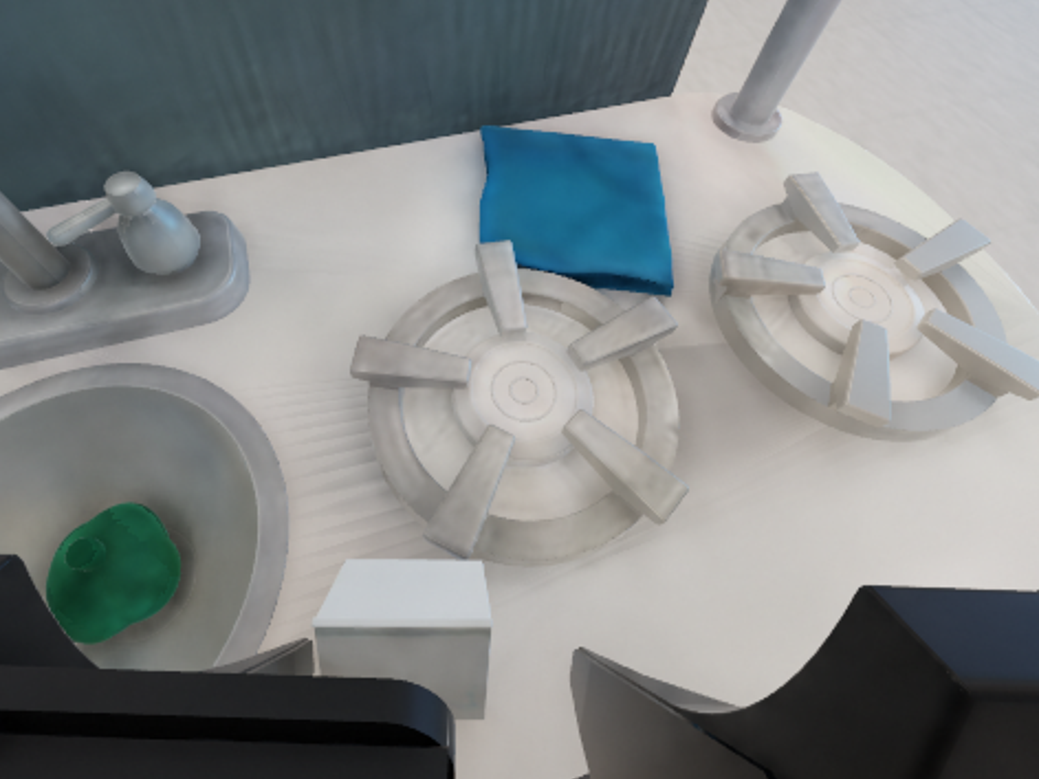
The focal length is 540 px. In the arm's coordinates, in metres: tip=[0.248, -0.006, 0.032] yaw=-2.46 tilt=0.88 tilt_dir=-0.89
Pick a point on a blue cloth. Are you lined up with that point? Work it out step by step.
Blue cloth: pixel (533, 183)
Going straight down, the gripper lands at: (443, 656)
Offset right in the picture ≈ 0.038 m
Offset up in the picture ≈ 0.219 m
Picture right, in the arm's axes = (cos(yaw), sin(yaw)) = (cos(-2.46), sin(-2.46)) = (-0.777, -0.630)
Picture up, in the arm's axes = (-sin(yaw), cos(yaw)) = (0.630, -0.777)
Move = offset right × picture right + offset up × picture up = 0.038 × (-0.777, -0.630) + 0.219 × (0.630, -0.777) = (0.108, -0.194) m
Goal = tip + move = (0.248, -0.006) + (0.108, -0.194) = (0.356, -0.200) m
Length of the move = √(0.108² + (-0.194)²) = 0.222 m
Lined up (within 0.02 m)? 0.222 ≥ 0.02, so no
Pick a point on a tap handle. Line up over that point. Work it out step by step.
Tap handle: pixel (175, 247)
Going straight down, the gripper lands at: (443, 656)
Offset right in the picture ≈ -0.123 m
Offset up in the picture ≈ 0.146 m
Picture right, in the arm's axes = (cos(yaw), sin(yaw)) = (cos(-2.46), sin(-2.46)) = (-0.777, -0.630)
Picture up, in the arm's axes = (-sin(yaw), cos(yaw)) = (0.630, -0.777)
Move = offset right × picture right + offset up × picture up = -0.123 × (-0.777, -0.630) + 0.146 × (0.630, -0.777) = (0.188, -0.036) m
Goal = tip + move = (0.248, -0.006) + (0.188, -0.036) = (0.436, -0.042) m
Length of the move = √(0.188² + (-0.036)²) = 0.191 m
Lined up before the move (within 0.02 m)? 0.191 ≥ 0.02, so no
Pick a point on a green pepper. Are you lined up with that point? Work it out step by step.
Green pepper: pixel (122, 557)
Going straight down, the gripper lands at: (443, 656)
Offset right in the picture ≈ -0.135 m
Offset up in the picture ≈ 0.031 m
Picture right, in the arm's axes = (cos(yaw), sin(yaw)) = (cos(-2.46), sin(-2.46)) = (-0.777, -0.630)
Picture up, in the arm's axes = (-sin(yaw), cos(yaw)) = (0.630, -0.777)
Move = offset right × picture right + offset up × picture up = -0.135 × (-0.777, -0.630) + 0.031 × (0.630, -0.777) = (0.124, 0.061) m
Goal = tip + move = (0.248, -0.006) + (0.124, 0.061) = (0.372, 0.055) m
Length of the move = √(0.124² + 0.061²) = 0.138 m
Lined up (within 0.02 m)? 0.138 ≥ 0.02, so no
